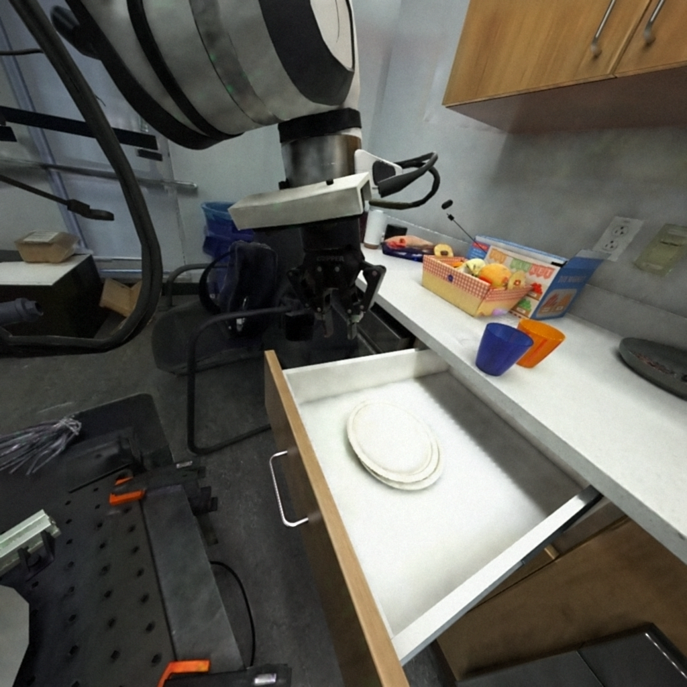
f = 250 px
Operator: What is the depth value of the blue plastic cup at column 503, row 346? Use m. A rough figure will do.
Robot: That's 0.43 metres.
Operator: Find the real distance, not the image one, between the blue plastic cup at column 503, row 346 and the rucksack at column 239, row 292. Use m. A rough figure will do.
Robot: approx 0.92 metres
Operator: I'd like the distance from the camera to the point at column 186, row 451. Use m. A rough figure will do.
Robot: The depth is 1.15 metres.
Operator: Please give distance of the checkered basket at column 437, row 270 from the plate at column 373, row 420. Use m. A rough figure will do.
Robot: ~0.51 metres
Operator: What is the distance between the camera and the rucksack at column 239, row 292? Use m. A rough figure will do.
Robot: I'd say 1.01 metres.
